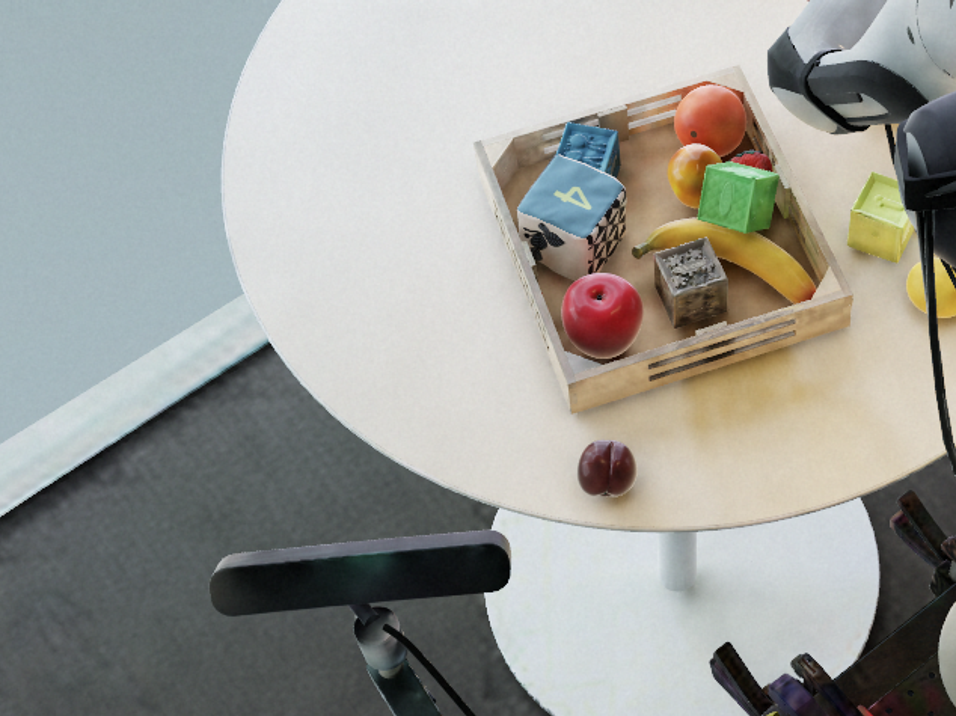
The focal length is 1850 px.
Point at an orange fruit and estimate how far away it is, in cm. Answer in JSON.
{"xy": [724, 116], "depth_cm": 181.5}
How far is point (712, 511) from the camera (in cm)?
167.5
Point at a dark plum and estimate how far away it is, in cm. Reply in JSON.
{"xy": [618, 472], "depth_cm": 164.5}
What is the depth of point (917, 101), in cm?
129.5
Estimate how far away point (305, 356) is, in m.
1.774
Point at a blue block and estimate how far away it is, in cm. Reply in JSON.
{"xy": [591, 210], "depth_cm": 174.5}
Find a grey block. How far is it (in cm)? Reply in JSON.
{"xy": [703, 293], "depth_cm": 173.4}
